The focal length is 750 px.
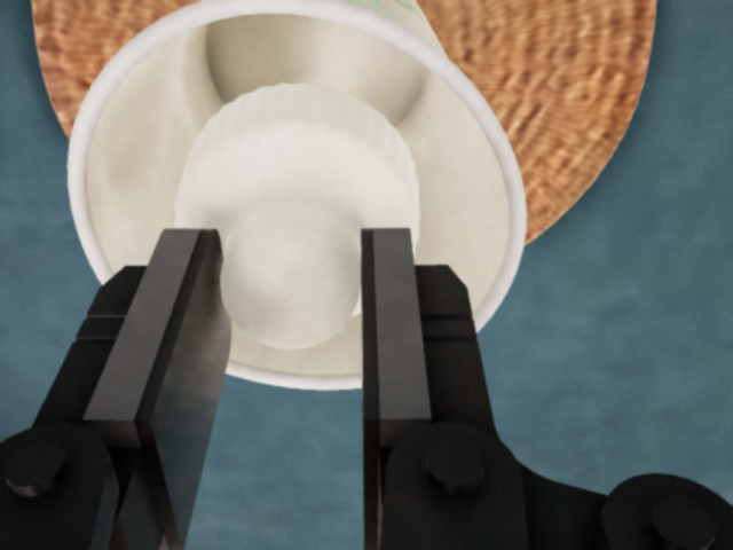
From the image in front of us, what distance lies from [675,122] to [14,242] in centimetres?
19.7

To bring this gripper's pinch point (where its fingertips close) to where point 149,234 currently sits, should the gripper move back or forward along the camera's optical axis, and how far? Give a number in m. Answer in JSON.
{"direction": "forward", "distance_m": 0.037}

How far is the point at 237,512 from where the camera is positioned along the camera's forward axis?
31.0 cm

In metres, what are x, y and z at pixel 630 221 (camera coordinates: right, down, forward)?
(0.080, -0.016, 0.227)

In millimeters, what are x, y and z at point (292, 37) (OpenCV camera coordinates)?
(-18, -57, 179)

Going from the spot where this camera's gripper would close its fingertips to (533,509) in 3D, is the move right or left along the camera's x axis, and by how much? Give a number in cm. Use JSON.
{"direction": "right", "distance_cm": 2.6}

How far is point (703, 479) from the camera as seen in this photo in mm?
300

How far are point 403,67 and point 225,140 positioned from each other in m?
0.089

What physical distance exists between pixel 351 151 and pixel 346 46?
8.4cm

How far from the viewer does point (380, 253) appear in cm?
9.5

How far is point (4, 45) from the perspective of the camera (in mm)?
193

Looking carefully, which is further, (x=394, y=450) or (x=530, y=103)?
(x=530, y=103)

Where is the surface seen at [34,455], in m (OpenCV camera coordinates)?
(-0.029, 0.016, 0.066)

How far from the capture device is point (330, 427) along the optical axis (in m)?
0.280

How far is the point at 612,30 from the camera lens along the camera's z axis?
18.5cm

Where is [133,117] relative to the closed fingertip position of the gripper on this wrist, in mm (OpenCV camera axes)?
(-31, -33, 30)

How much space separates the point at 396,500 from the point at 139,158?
0.097 meters

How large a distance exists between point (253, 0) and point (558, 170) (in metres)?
0.129

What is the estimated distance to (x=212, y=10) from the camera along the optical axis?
0.099m

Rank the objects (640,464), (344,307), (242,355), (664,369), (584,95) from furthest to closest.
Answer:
(640,464), (664,369), (584,95), (242,355), (344,307)

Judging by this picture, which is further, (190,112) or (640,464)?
(640,464)

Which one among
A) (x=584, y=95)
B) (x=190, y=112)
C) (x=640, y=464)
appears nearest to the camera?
(x=190, y=112)

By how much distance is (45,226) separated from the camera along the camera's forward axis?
0.226 metres

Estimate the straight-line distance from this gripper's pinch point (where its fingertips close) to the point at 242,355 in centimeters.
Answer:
4.1

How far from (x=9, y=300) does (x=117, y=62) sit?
0.166 m

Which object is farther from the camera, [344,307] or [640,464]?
[640,464]

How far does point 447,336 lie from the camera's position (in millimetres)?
89
